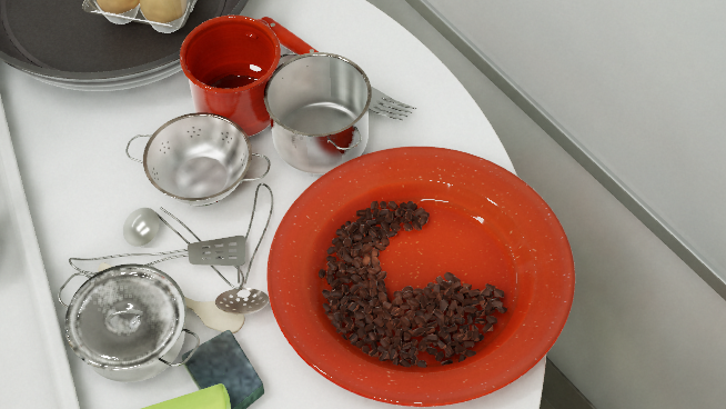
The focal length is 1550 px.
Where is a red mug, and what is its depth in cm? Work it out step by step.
Position in the image: (228, 76)
Endpoints: (221, 115), (236, 15)
Size in pixels = sqrt((236 - 221)**2 + (115 - 15)**2) = 101 px
Real size ~ 9.5 cm
Depth = focal length * real size / size in pixels = 1550 * 9.5 / 101 = 145.8 cm
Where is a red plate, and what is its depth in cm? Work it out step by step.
Position in the image: (534, 259)
Endpoints: (266, 276), (574, 276)
Size in pixels = 574 - 266 = 308 px
Real size ~ 26.1 cm
Depth = focal length * real size / size in pixels = 1550 * 26.1 / 308 = 131.3 cm
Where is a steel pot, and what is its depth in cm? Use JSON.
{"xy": [160, 367], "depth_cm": 128.2}
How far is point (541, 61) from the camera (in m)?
1.58
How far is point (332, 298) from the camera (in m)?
1.32
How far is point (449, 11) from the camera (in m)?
1.70
